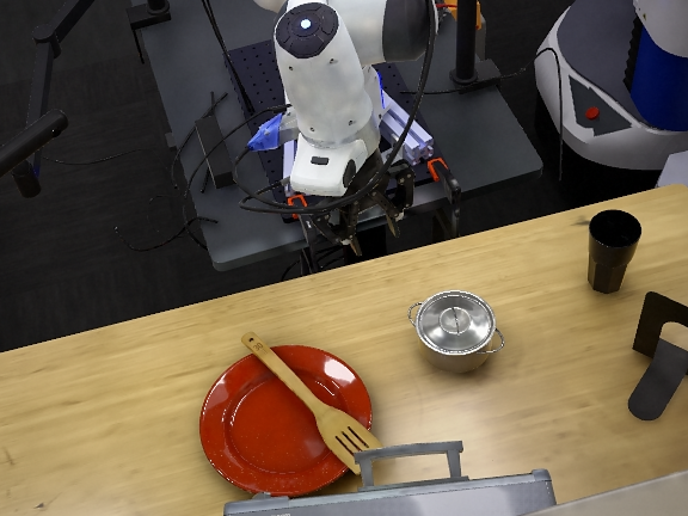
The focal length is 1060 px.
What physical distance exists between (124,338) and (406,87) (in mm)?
706

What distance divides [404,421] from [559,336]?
28.2 centimetres

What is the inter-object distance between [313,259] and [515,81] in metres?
1.415

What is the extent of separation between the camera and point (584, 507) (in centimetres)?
26.8

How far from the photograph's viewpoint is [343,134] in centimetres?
117.1

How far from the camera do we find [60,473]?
5.126 feet

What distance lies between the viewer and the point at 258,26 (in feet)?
7.022

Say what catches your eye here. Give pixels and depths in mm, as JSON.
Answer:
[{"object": "wooden slotted spatula", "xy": [331, 429], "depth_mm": 1540}, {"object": "black metal bookend", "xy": [650, 321], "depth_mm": 1552}, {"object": "silver pot lid", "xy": [468, 318], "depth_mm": 1609}, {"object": "black plastic cup", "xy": [607, 253], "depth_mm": 1604}]

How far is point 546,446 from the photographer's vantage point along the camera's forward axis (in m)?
1.534

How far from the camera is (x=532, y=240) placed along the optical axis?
1774mm

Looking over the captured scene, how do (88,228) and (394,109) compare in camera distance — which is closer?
(394,109)

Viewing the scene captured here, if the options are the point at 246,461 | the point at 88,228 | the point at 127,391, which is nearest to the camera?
the point at 246,461

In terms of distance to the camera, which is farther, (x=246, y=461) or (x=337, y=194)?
(x=246, y=461)

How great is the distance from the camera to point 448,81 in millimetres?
2004

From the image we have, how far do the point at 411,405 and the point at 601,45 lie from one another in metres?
1.342

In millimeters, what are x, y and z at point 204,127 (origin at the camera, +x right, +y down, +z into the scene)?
(-253, -238, 1924)

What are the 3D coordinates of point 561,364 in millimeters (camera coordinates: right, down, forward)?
(330, 162, 1618)

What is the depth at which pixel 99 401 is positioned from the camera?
64.44 inches
